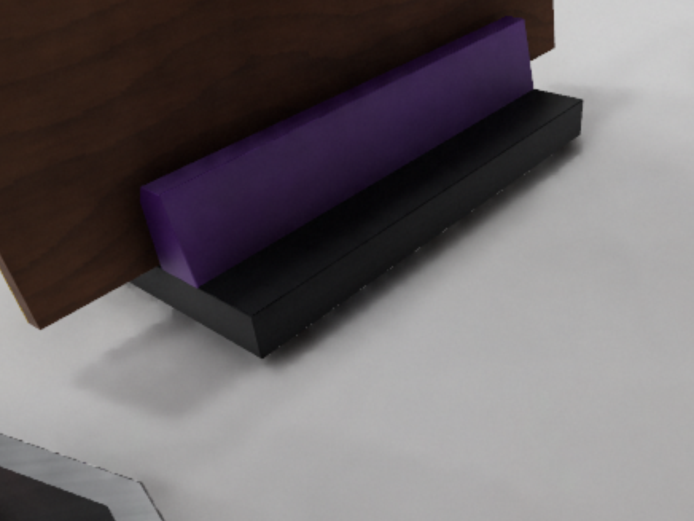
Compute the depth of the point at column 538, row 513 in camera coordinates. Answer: 7.3 cm
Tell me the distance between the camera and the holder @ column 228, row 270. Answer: 10.3 cm
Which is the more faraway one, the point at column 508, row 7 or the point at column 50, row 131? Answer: the point at column 508, row 7
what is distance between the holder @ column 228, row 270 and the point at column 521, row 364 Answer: 4.2 cm
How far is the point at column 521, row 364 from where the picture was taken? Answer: 9.2 cm
